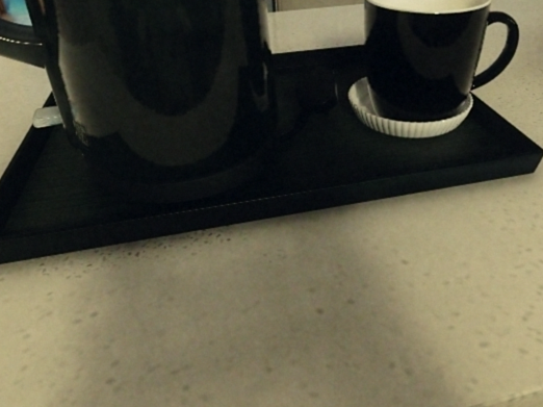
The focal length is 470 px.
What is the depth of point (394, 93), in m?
0.344
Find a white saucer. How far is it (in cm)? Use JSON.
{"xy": [366, 108], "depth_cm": 39.8}
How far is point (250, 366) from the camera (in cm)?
20.5
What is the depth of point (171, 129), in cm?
27.0
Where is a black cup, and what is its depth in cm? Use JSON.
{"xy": [433, 20], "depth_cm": 30.5}
